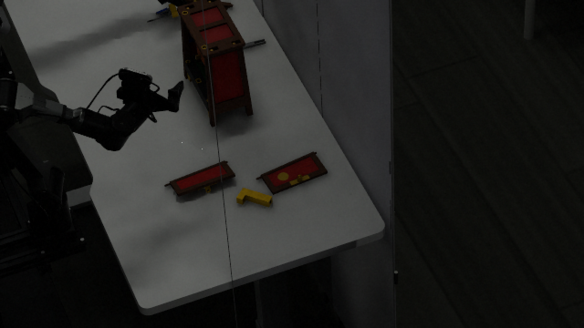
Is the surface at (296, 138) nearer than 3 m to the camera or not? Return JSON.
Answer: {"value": false}
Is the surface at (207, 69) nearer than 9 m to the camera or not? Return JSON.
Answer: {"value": true}
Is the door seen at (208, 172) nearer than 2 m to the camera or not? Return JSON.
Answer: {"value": false}
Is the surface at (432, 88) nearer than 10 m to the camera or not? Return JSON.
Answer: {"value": true}
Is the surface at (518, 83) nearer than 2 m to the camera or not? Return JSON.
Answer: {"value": false}
